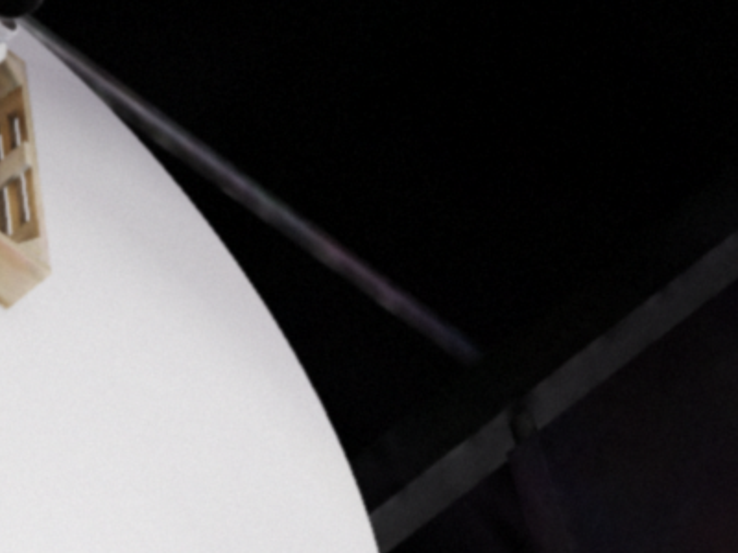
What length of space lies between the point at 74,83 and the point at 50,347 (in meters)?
0.43

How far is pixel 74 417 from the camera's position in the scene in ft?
7.17

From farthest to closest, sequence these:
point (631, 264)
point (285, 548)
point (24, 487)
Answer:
1. point (631, 264)
2. point (285, 548)
3. point (24, 487)

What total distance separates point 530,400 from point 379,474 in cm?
20.8

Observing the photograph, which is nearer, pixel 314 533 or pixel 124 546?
pixel 124 546

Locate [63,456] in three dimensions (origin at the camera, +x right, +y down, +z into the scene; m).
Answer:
(-0.234, 0.138, 2.133)

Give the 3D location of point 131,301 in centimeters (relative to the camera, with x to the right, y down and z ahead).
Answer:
(-20.5, 2.1, 239.3)

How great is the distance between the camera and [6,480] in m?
2.04

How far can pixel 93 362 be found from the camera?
2266mm

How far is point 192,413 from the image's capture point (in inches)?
92.65

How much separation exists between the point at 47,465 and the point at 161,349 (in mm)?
296

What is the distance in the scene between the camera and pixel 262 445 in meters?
2.42

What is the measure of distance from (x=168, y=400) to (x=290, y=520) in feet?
0.50

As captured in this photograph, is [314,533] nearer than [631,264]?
Yes

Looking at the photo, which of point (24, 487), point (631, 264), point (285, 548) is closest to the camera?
point (24, 487)

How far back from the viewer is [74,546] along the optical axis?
206.3 cm

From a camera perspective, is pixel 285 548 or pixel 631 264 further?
pixel 631 264

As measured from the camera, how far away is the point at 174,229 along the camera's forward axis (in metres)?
2.56

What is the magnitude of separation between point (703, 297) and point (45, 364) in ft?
4.60

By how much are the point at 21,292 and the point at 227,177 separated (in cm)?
93.4

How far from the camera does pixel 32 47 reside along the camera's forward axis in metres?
2.55

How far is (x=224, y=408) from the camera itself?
240.8 cm

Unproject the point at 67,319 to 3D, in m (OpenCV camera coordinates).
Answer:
(-0.247, 0.035, 2.276)
